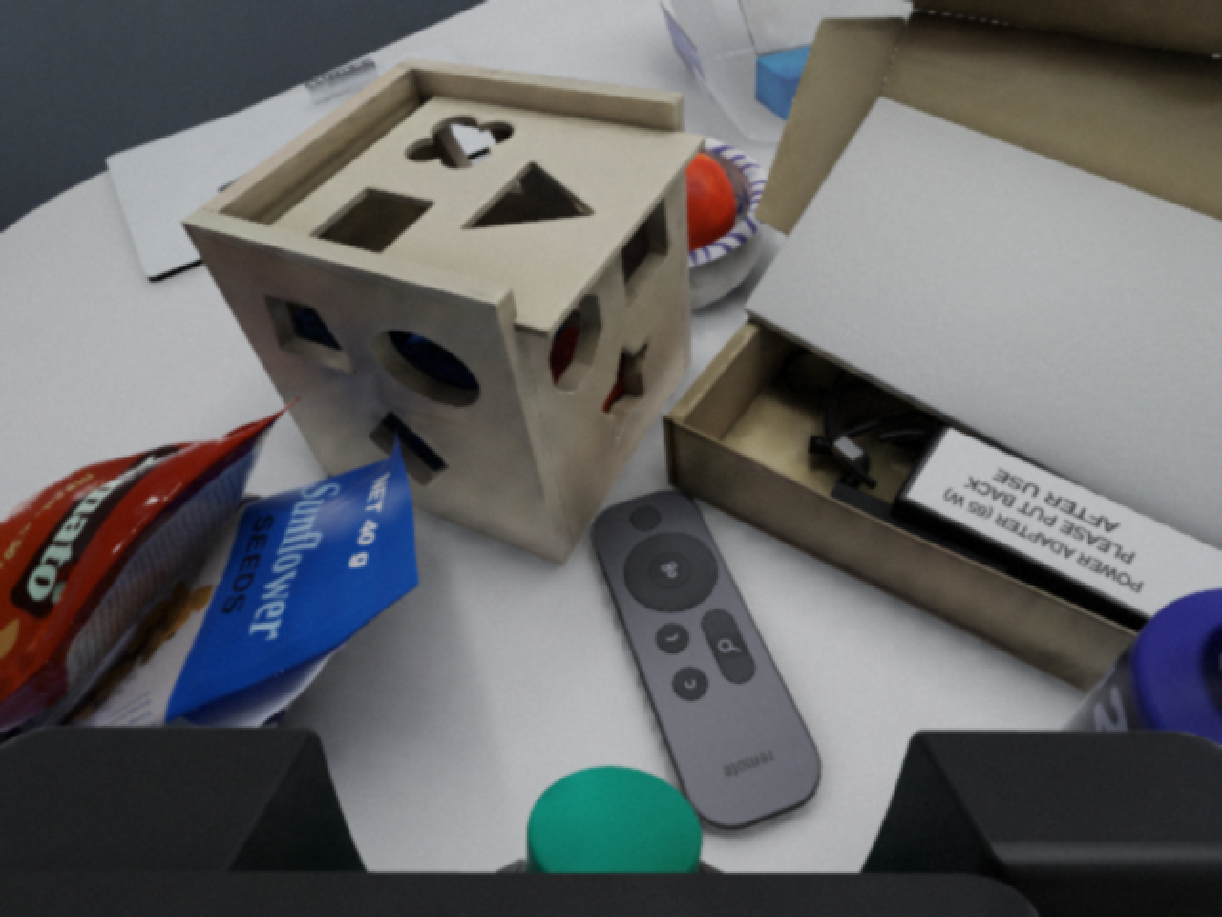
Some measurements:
Query: Find the true width of the dark grey remote.
Result: For the dark grey remote, the width is 0.049 meters.
Query: What's your best estimate of how long the dark grey remote is?
Result: The estimate for the length of the dark grey remote is 0.142 meters.
Query: Tell me the distance from the viewpoint to the wooden shape sorter cube at (354, 193).
Result: From the lens, the wooden shape sorter cube at (354, 193) is about 0.312 meters away.
